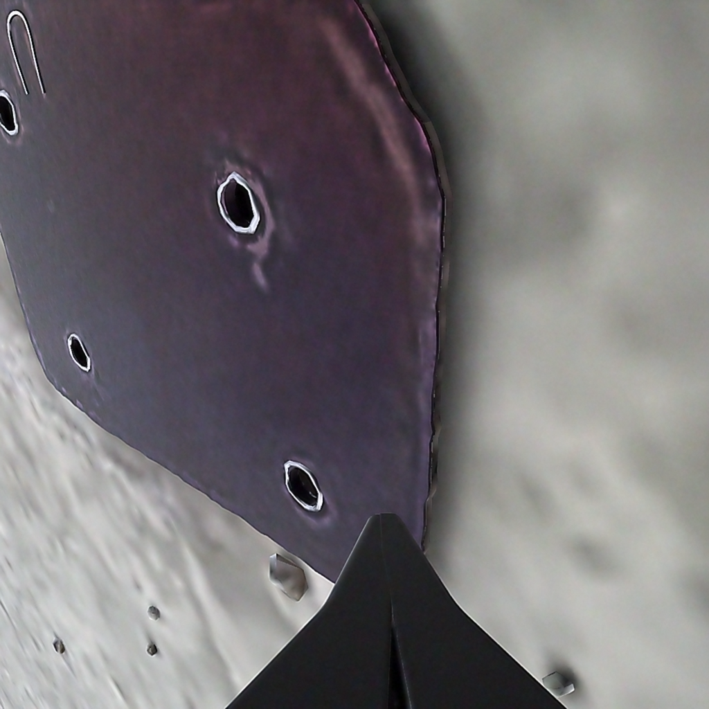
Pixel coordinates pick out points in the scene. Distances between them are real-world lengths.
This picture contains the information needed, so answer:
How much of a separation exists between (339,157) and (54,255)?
14.7cm

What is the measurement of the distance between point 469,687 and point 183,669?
1.017 ft

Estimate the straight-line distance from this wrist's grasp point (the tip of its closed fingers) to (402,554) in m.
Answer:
0.023

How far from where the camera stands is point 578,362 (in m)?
0.129

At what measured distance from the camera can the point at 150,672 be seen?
373 mm

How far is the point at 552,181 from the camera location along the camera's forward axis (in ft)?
0.392

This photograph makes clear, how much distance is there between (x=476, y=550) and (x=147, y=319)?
0.117 metres

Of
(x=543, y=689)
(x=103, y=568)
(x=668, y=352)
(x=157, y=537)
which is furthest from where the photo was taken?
(x=103, y=568)

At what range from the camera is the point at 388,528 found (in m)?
0.105

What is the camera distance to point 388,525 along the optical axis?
10.7 cm

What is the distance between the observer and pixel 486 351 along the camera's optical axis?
14.2cm

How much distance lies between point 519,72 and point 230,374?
0.363 ft

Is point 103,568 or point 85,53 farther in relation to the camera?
point 103,568

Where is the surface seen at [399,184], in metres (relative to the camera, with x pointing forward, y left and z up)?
(0.130, -0.008, 0.031)

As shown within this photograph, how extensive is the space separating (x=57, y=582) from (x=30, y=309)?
23.0 cm

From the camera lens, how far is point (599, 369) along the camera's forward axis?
12.6cm

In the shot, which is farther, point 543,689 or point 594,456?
point 594,456

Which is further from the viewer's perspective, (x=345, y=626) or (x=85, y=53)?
(x=85, y=53)

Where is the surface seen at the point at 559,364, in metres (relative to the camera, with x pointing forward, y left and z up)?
(0.132, -0.038, -0.002)

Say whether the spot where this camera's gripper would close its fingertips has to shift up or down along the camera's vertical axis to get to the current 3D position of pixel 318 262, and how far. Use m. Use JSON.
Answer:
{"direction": "up", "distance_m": 0.051}

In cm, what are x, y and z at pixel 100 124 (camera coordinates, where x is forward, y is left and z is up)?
(19.4, 6.9, 6.2)

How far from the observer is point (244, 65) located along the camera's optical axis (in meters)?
0.147

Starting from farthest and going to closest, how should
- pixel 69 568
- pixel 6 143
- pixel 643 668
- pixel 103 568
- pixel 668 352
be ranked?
pixel 69 568, pixel 103 568, pixel 6 143, pixel 643 668, pixel 668 352

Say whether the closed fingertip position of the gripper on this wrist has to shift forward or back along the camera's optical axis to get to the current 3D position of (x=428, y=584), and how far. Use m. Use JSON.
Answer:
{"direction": "back", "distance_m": 0.032}

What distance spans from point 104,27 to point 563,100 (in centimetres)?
12.0

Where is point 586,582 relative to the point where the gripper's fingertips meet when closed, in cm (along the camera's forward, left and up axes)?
(2.8, -4.2, -1.5)

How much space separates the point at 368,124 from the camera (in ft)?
0.426
